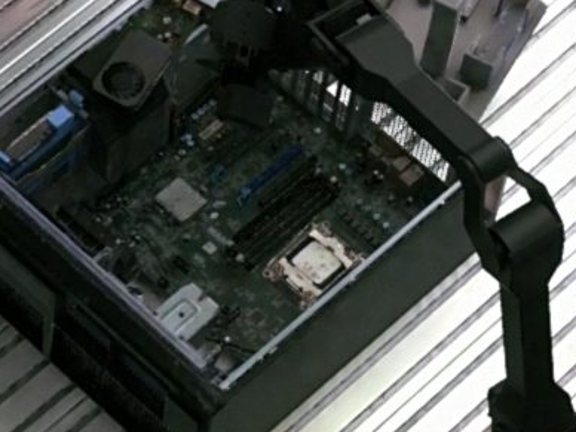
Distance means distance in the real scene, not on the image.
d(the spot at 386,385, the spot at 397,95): 0.43 m.
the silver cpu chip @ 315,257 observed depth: 3.79 m.
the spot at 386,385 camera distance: 3.75 m.
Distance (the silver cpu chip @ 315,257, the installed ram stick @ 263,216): 0.07 m.
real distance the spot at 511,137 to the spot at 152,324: 0.58 m.
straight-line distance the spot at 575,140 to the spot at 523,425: 0.51 m.
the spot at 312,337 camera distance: 3.60 m.
